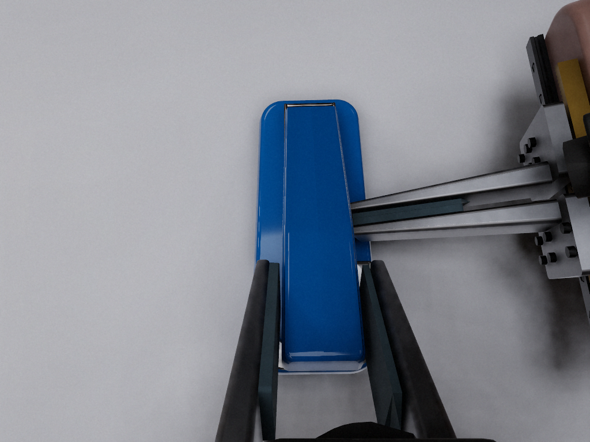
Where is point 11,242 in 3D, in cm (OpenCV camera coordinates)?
(-14.2, 1.1, 18.4)

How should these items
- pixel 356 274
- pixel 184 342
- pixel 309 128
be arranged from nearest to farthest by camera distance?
pixel 356 274
pixel 309 128
pixel 184 342

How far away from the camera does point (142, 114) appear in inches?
7.85

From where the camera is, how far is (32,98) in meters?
0.202

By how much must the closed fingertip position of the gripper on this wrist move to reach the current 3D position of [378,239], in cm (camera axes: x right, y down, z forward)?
(2.9, -1.3, 4.5)

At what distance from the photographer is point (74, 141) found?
0.196 m

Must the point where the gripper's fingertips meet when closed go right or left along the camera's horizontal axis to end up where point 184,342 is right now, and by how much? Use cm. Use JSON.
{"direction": "left", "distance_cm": 6.0}

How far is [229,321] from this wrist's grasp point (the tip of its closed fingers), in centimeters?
7.3

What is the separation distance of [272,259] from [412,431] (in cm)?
10.6

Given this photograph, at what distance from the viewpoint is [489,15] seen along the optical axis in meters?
0.212

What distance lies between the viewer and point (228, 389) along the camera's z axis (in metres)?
0.078

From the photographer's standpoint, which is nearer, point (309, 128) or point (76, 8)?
point (309, 128)

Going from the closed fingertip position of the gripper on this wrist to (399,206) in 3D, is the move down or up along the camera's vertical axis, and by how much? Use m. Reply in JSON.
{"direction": "up", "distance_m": 0.027}

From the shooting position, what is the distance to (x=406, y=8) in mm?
213

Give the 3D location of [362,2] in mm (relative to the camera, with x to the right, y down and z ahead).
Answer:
(39, -128, 214)

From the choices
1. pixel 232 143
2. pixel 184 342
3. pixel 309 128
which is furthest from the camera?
pixel 232 143

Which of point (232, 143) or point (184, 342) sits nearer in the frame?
point (184, 342)

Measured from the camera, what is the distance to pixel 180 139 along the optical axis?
196mm

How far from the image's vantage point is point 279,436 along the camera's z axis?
0.165 metres

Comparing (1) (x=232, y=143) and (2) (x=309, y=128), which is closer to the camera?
(2) (x=309, y=128)

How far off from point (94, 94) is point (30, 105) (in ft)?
0.114

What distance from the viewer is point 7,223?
0.186 meters

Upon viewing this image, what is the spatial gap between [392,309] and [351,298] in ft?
0.041

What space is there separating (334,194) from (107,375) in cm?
13.7

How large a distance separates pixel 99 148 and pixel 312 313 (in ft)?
0.514

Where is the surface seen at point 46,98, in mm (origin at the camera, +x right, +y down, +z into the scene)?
(-136, -67, 202)

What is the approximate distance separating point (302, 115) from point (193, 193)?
2.80 inches
